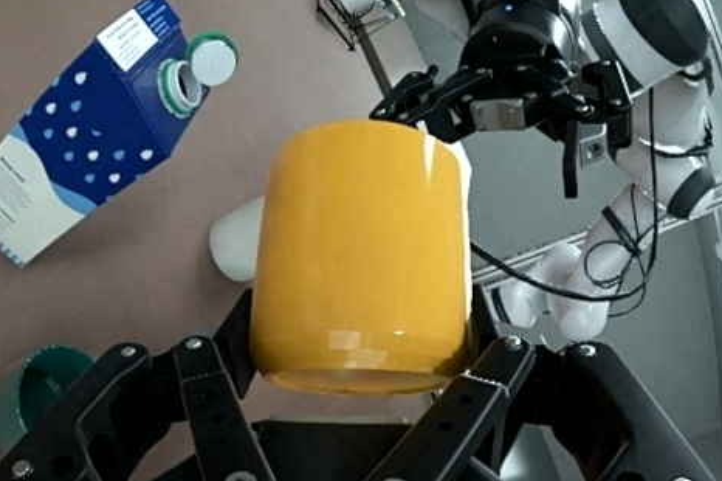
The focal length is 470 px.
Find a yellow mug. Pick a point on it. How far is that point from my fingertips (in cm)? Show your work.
Where the fingertips would meet: pixel (364, 303), depth ~ 16.7 cm
Yellow mug: pixel (347, 312), depth ~ 11.4 cm
Ahead = object depth - fingertip depth = 11.4 - 16.7 = -5.3 cm
Right of the fingertips ~ 0.2 cm
Down from the fingertips ~ -0.6 cm
Straight-line distance = sqrt(ahead**2 + right**2 + down**2) = sqrt((-5.3)**2 + 0.2**2 + (-0.6)**2) = 5.3 cm
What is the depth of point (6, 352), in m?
0.226
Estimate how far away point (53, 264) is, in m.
0.289
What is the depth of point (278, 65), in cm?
82.1
